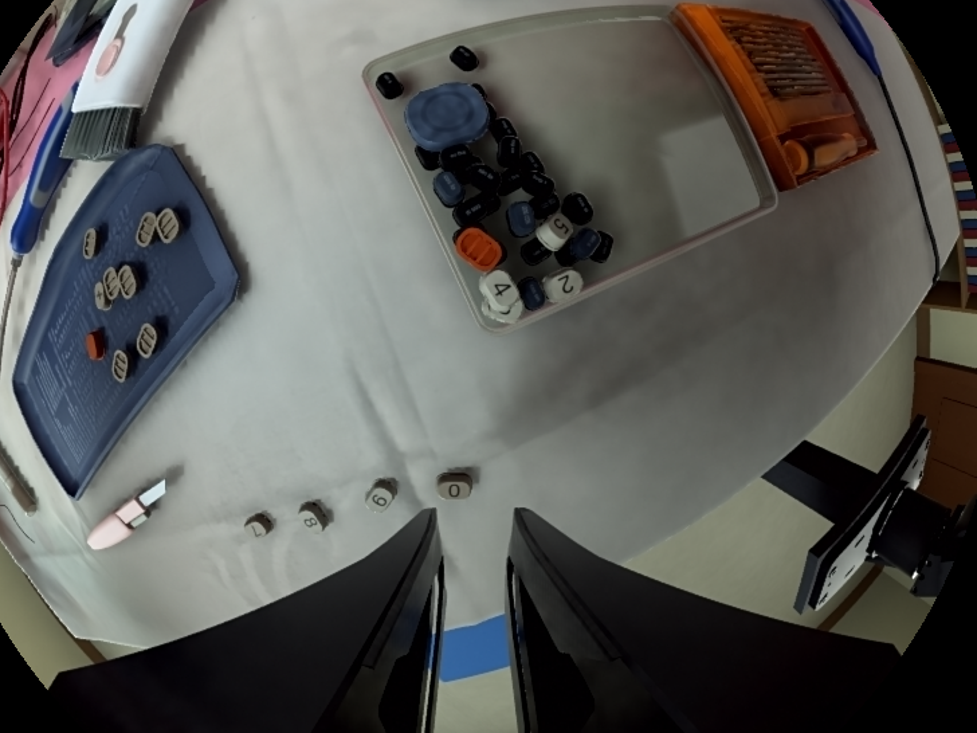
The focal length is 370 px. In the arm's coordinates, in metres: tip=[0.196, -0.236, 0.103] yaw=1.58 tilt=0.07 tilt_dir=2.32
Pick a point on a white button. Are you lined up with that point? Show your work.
White button: pixel (502, 285)
Where the gripper would land: (466, 482)
Error right in the image ≈ 0.009 m
Error up in the image ≈ 0.057 m
Image right, in the arm's axes = (cos(yaw), sin(yaw)) = (cos(1.58), sin(1.58)) = (-0.009, 1.000)
Image up, in the arm's axes = (-sin(yaw), cos(yaw)) = (-1.000, -0.009)
Move = error right · image right + error up · image up = 0.009 · (-0.009, 1.000) + 0.057 · (-1.000, -0.009) = (-0.057, 0.008) m
Target = tip + move = (0.196, -0.236) + (-0.057, 0.008) = (0.139, -0.228) m
Distance to move = √((-0.057)² + 0.008²) = 0.058 m
Lined up (within 0.02 m)? 0.058 ≥ 0.02, so no
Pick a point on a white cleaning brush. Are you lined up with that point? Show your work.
White cleaning brush: pixel (106, 129)
Where the gripper would land: (466, 482)
Error right in the image ≈ -0.128 m
Error up in the image ≈ 0.121 m
Image right, in the arm's axes = (cos(yaw), sin(yaw)) = (cos(1.58), sin(1.58)) = (-0.009, 1.000)
Image up, in the arm's axes = (-sin(yaw), cos(yaw)) = (-1.000, -0.009)
Move = error right · image right + error up · image up = -0.128 · (-0.009, 1.000) + 0.121 · (-1.000, -0.009) = (-0.120, -0.129) m
Target = tip + move = (0.196, -0.236) + (-0.120, -0.129) = (0.076, -0.365) m
Distance to move = √((-0.120)² + (-0.129)²) = 0.176 m
Lined up (within 0.02 m)? 0.176 ≥ 0.02, so no
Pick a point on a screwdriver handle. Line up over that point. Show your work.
Screwdriver handle: pixel (832, 153)
Where the gripper would land: (466, 482)
Error right in the image ≈ 0.159 m
Error up in the image ≈ 0.126 m
Image right, in the arm's axes = (cos(yaw), sin(yaw)) = (cos(1.58), sin(1.58)) = (-0.009, 1.000)
Image up, in the arm's axes = (-sin(yaw), cos(yaw)) = (-1.000, -0.009)
Move = error right · image right + error up · image up = 0.159 · (-0.009, 1.000) + 0.126 · (-1.000, -0.009) = (-0.127, 0.158) m
Target = tip + move = (0.196, -0.236) + (-0.127, 0.158) = (0.069, -0.078) m
Distance to move = √((-0.127)² + 0.158²) = 0.203 m
Lined up before the move (within 0.02 m)? 0.203 ≥ 0.02, so no
